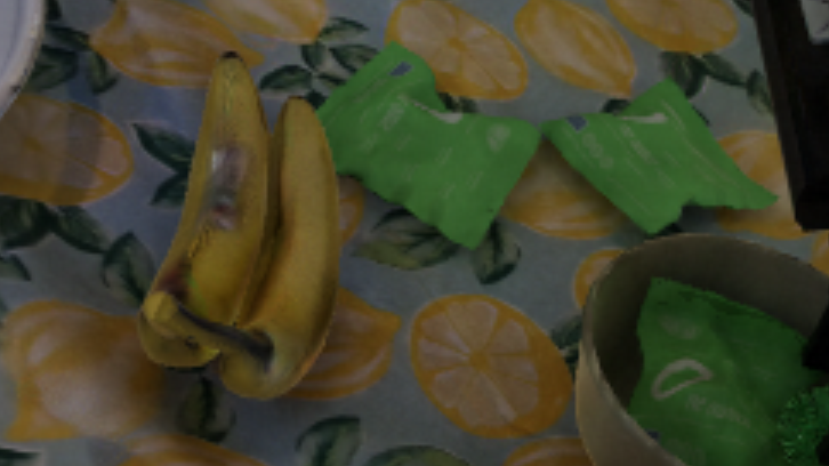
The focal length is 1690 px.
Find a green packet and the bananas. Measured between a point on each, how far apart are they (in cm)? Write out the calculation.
Green packet: pixel (460, 162), depth ≈ 79.4 cm
Bananas: pixel (282, 275), depth ≈ 69.4 cm
Difference in the image plane ≈ 9.9 cm
Depth difference = 79.4 − 69.4 = 10.0 cm
Straight-line distance = √(difference in the image plane² + depth difference²) = √(9.9² + 10.0²) = 14.1 cm
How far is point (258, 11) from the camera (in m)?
0.857
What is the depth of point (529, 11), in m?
0.912
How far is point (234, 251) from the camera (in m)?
0.699
